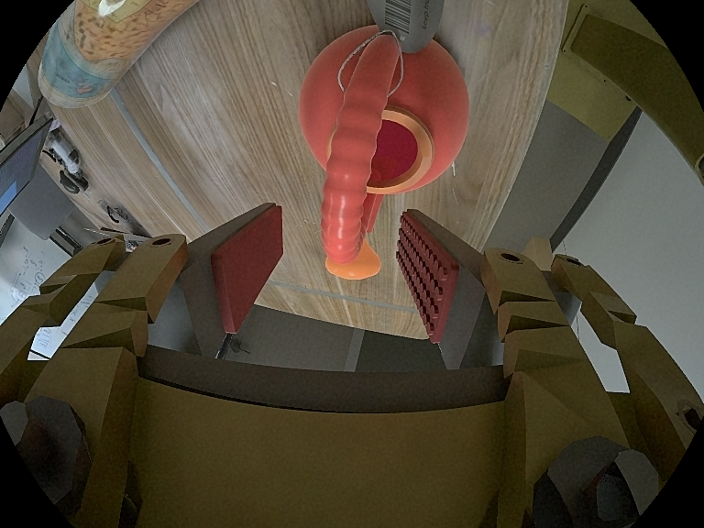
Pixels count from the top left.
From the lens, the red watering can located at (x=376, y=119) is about 8.1 cm away.
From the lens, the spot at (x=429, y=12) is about 8.3 cm away.
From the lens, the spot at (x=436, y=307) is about 6.0 cm away.
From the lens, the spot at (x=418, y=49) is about 10.1 cm away.
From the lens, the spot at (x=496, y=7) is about 9.3 cm away.
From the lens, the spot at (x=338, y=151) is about 8.3 cm away.
